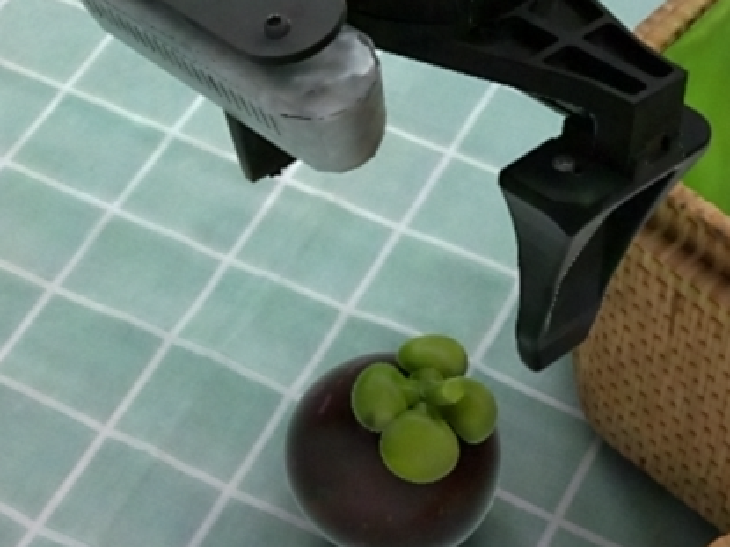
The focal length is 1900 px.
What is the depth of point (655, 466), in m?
0.580
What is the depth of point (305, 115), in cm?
36.8
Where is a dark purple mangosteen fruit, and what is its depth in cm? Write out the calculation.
Pixel: (396, 477)
Edge pixels: (290, 490), (496, 423)
Apparent size = sqrt((496 - 290)^2 + (490 - 423)^2) = 217 px
Physical size: about 6.4 cm
Distance = focal length * physical size / apparent size = 1900 * 6.4 / 217 = 56.0 cm
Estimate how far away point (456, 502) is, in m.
0.543
